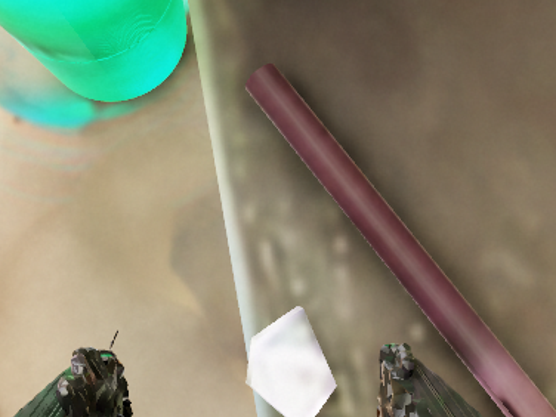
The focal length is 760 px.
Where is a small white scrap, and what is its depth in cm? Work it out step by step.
Position in the image: (305, 374)
Edge pixels: (259, 332), (330, 394)
Size in pixels = sqrt((330 - 259)^2 + (394 - 332)^2) = 94 px
Actual size: about 1.8 cm
Depth = focal length * actual size / size in pixels = 760 * 1.8 / 94 = 14.6 cm
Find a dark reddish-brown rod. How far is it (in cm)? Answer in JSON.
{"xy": [326, 158], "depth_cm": 14.8}
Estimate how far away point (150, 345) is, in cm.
92.2
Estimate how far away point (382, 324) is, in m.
0.149
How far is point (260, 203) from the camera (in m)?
0.156
